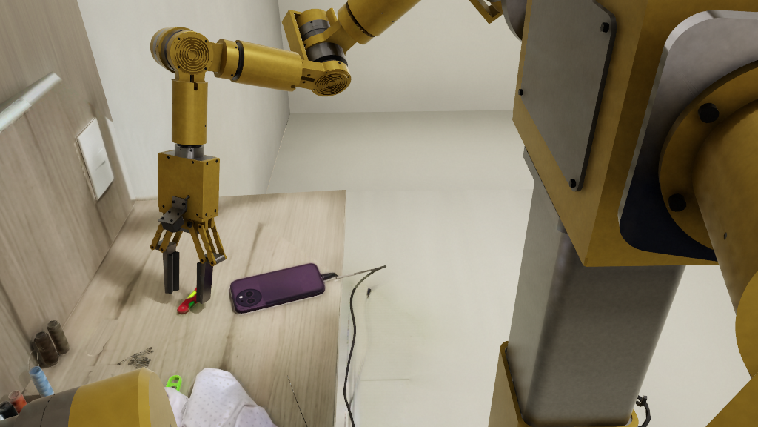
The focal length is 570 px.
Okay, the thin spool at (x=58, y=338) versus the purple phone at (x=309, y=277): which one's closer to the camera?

the thin spool

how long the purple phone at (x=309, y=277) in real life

about 152 mm

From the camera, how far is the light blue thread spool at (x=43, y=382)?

about 769 mm

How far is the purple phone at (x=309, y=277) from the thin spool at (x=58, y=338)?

about 386 mm

